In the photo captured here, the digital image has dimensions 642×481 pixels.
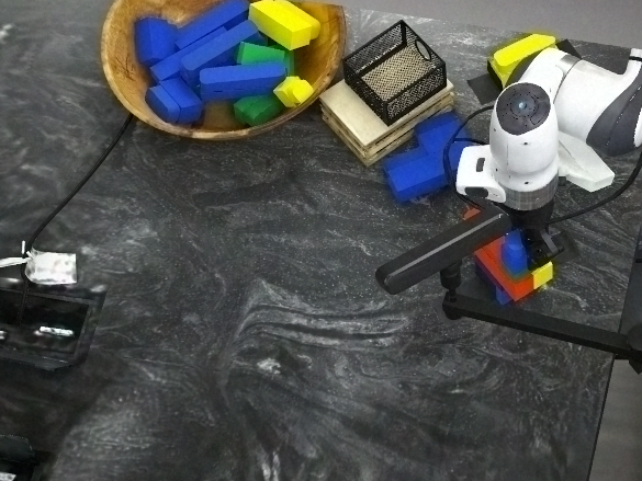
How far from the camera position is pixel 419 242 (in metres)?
4.09

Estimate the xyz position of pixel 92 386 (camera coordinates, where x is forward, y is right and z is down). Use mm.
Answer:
(4008, -316, 202)

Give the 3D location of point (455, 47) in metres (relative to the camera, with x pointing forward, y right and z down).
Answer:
(4.255, 0.198, -0.283)

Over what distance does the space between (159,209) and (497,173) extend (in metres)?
0.64

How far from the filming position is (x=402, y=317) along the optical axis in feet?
13.21

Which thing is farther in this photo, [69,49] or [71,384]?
[69,49]

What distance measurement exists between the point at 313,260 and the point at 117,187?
1.025ft

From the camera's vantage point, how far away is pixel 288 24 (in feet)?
13.81

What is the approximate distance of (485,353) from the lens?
13.081 ft

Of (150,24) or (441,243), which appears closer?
(441,243)

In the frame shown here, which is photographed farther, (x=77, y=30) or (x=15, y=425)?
(x=77, y=30)

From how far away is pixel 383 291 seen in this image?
4050mm

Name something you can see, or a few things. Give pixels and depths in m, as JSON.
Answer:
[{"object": "green building block", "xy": [252, 50], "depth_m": 4.181}, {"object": "blue building block", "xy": [515, 251], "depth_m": 3.857}, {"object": "yellow building block", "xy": [288, 31], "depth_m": 4.201}]

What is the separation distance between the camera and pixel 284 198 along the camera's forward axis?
13.590 feet

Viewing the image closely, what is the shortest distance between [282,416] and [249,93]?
50.9cm

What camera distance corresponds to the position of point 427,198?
412.4 centimetres

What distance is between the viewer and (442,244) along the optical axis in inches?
136.70

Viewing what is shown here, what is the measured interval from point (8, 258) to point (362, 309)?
512 mm
